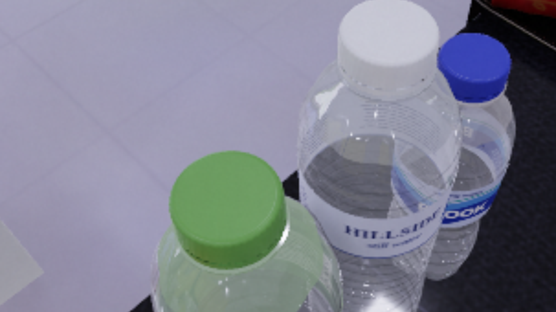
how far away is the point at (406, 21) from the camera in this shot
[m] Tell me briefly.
0.194 m, roughly.
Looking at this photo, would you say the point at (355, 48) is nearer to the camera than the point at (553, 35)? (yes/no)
yes
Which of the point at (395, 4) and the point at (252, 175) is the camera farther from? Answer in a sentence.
The point at (395, 4) is more distant.
